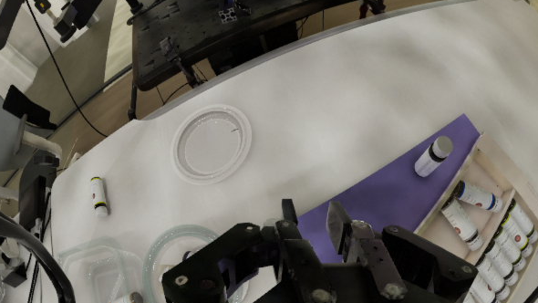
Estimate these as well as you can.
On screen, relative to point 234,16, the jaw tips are lower.
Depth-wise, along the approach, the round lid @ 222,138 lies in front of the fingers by 20.4 cm.
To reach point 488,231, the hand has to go right.
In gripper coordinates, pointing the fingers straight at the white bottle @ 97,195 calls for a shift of 33.4 cm to the left and 6.4 cm down.
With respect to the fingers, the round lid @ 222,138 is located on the left.
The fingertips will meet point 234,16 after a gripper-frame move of 9.8 cm to the left, 25.9 cm up and 32.0 cm forward.
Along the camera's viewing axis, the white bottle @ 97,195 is 36.1 cm out.
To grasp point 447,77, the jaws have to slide right.
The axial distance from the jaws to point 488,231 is 3.5 cm.
